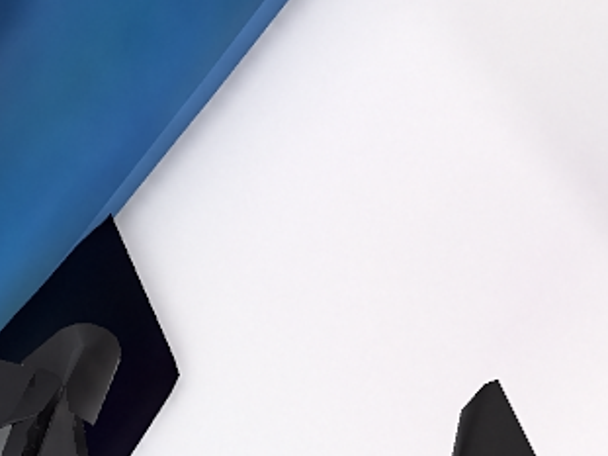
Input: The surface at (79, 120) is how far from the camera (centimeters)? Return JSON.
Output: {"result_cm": 30.0}
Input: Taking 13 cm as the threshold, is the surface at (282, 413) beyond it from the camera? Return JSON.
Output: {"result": true}
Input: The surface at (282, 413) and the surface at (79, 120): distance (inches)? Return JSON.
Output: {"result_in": 4.8}
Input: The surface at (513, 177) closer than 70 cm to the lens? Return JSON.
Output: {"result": true}
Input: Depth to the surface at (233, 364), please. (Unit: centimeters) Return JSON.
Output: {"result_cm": 30.6}
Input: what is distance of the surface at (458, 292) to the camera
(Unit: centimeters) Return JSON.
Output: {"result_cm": 31.4}
